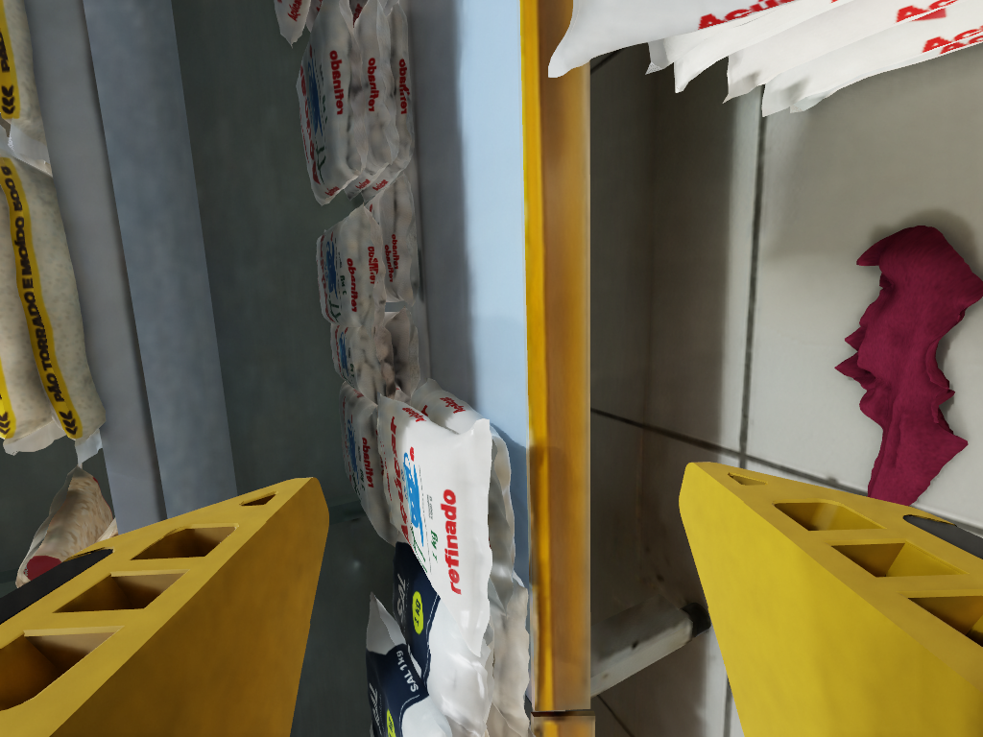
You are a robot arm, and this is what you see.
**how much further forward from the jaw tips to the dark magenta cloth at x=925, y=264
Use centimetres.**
Approximately 18.6 centimetres.

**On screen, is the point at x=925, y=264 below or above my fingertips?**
In the picture, the point at x=925, y=264 is above the fingertips.

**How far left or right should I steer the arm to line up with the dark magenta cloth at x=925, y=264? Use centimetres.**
26.7 centimetres to the right, roughly.

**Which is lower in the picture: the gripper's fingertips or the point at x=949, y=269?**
The gripper's fingertips are lower in the picture.

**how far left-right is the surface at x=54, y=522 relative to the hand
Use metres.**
Just about 0.304 metres to the left.

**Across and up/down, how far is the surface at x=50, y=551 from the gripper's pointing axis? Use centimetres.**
Move 28.1 centimetres to the left and 16.6 centimetres down.

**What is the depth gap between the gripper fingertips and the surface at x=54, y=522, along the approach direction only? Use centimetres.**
13.7 centimetres along the approach axis.

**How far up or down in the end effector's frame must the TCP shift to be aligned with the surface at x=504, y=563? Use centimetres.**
Go 22.5 centimetres down.

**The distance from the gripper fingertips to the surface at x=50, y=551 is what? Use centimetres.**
The surface at x=50, y=551 is 34.5 centimetres away.

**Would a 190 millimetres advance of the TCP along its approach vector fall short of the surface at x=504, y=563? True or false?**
false

